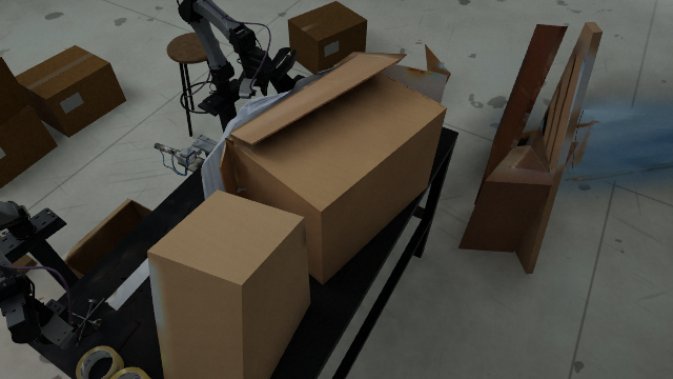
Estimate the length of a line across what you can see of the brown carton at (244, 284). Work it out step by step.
Real span ≈ 40.5 cm
Opposite edges: (150, 284), (308, 284)
Apparent span = 308 - 150 = 158 px
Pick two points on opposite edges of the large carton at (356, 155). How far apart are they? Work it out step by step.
Real span ≈ 53.0 cm
Opposite edges: (296, 91), (405, 207)
Apparent span = sqrt((405 - 296)^2 + (207 - 91)^2) = 159 px
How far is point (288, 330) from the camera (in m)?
1.225
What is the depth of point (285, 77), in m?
1.899
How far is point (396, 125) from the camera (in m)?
1.301
